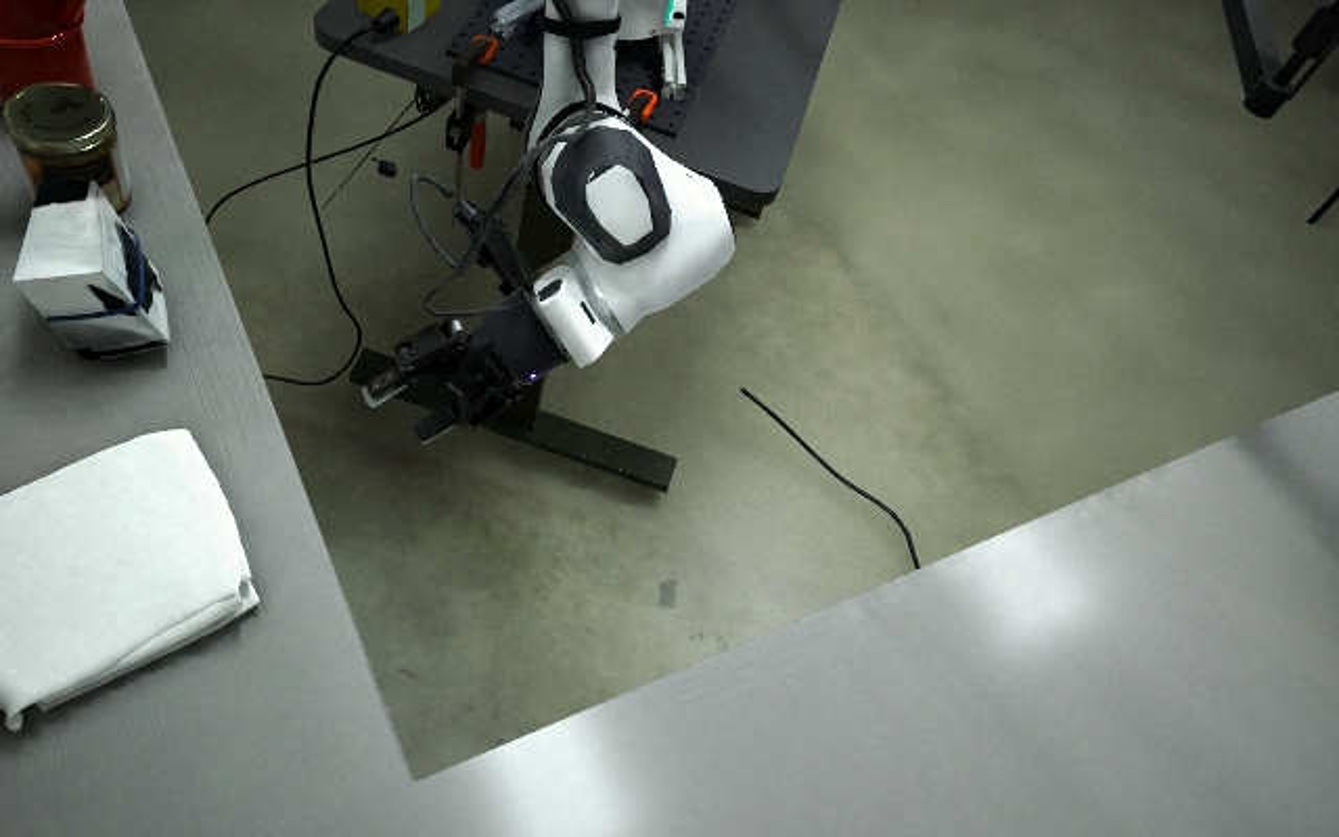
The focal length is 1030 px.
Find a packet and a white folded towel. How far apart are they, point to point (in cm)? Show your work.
Packet: at (114, 273), depth ~ 70.8 cm
White folded towel: at (126, 574), depth ~ 64.9 cm
Offset across the image ~ 20.2 cm
Depth offset = 70.8 - 64.9 = 5.9 cm
Straight-line distance = sqrt(offset across the image**2 + depth offset**2) = sqrt(20.2**2 + 5.9**2) = 21.0 cm
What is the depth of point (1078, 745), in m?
0.760
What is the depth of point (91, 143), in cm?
77.7
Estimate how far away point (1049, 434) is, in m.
2.246
